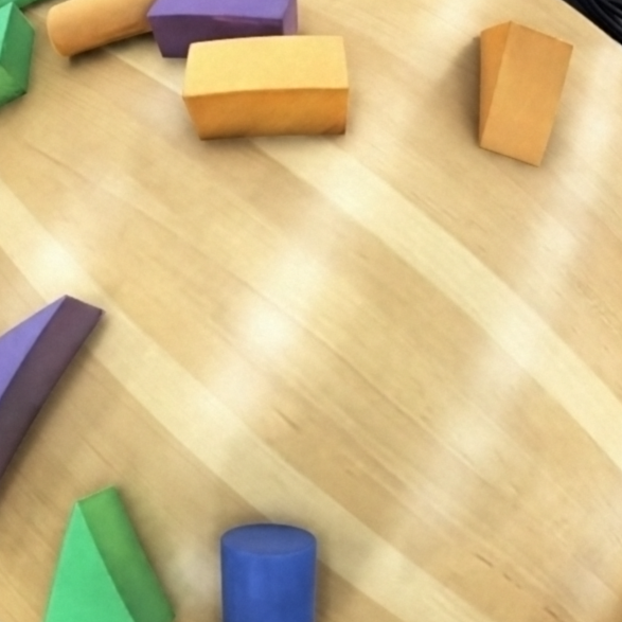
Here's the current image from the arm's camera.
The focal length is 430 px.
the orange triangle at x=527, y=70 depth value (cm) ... 18.2
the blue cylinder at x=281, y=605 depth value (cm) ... 13.1
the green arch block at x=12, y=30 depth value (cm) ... 20.1
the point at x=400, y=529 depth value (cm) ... 17.3
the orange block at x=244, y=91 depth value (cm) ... 17.4
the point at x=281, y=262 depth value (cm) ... 19.7
